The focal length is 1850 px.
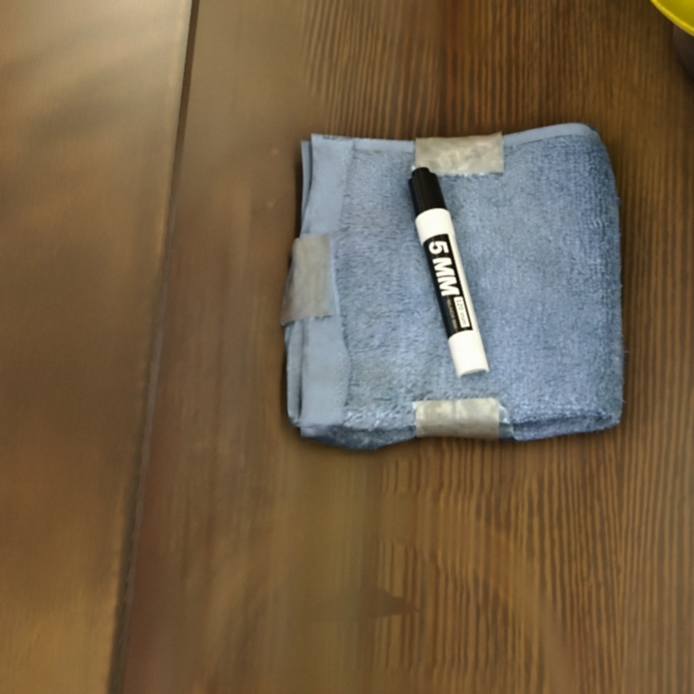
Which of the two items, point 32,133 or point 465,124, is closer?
point 32,133

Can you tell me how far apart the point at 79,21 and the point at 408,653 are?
0.349 metres

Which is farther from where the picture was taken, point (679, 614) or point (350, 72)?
point (350, 72)

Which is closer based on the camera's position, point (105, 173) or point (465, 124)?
point (105, 173)

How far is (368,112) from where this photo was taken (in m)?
1.026

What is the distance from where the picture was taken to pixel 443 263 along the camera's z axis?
0.942 meters

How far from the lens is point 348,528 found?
3.042 feet

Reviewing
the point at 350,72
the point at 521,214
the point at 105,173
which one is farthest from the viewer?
the point at 350,72

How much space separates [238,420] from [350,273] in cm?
9.6

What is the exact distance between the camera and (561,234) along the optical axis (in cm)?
95.5

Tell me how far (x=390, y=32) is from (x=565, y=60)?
10.0cm

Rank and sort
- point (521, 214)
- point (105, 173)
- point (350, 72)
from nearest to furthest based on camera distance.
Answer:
1. point (105, 173)
2. point (521, 214)
3. point (350, 72)

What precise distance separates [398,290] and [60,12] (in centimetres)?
22.0

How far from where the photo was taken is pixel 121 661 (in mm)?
780

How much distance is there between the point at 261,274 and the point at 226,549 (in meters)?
0.154

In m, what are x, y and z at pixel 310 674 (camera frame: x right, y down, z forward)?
(-0.018, 0.159, 0.898)

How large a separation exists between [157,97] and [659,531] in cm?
32.3

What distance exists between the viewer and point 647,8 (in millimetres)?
1037

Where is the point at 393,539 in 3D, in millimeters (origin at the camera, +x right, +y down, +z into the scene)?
(23, 96, 923)

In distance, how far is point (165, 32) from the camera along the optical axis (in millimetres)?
904

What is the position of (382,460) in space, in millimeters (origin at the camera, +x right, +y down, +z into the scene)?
(18, 58, 941)

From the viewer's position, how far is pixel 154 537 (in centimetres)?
93.4

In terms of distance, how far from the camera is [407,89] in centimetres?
103.0
